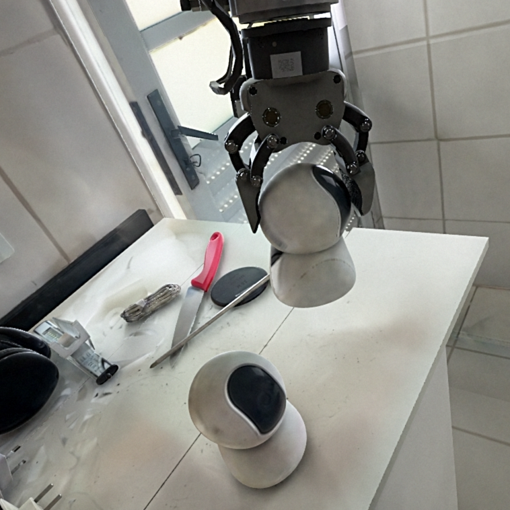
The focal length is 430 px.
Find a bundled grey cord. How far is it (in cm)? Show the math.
Position in the image: (165, 297)
Edges: (123, 319), (180, 285)
Size in pixels = √((180 − 123)² + (319 − 285)²) = 66 px
Real size ≈ 9.3 cm
Depth = focal length × real size / size in pixels = 430 × 9.3 / 66 = 60.6 cm
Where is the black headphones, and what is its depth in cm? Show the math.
Position in the image: (0, 356)
Edges: (2, 327), (2, 435)
Size in pixels = 435 − 327 = 108 px
Real size ≈ 14.0 cm
Depth = focal length × real size / size in pixels = 430 × 14.0 / 108 = 55.7 cm
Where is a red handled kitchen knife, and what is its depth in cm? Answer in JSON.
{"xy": [204, 277], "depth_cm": 63.7}
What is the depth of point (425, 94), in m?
1.407
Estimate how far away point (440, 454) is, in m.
0.738
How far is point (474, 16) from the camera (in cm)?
120.4
